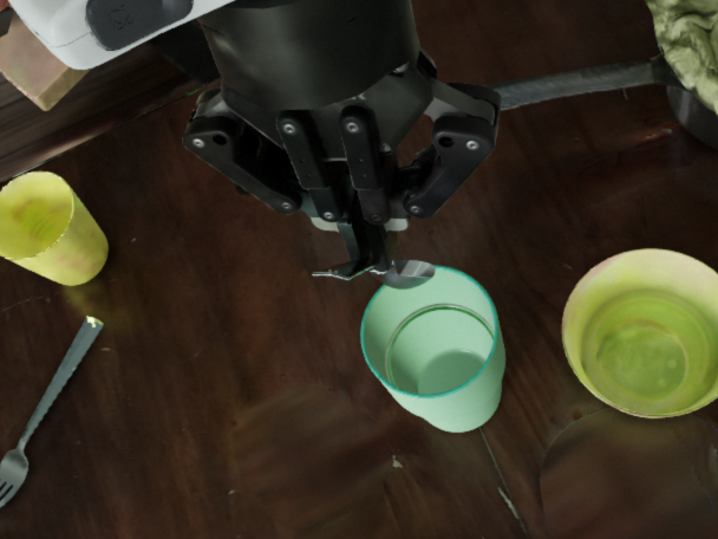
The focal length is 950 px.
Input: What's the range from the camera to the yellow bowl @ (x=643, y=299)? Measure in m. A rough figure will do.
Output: About 0.70 metres
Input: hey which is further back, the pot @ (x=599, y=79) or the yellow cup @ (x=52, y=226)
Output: The yellow cup
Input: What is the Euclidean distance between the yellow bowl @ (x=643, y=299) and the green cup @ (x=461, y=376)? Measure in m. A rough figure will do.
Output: About 0.14 metres
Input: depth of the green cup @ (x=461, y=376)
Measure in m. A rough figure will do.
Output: About 0.70 metres
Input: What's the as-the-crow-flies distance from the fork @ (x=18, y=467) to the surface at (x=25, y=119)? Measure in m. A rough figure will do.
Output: About 1.26 metres
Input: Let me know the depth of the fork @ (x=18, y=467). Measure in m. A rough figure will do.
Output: About 0.76 metres
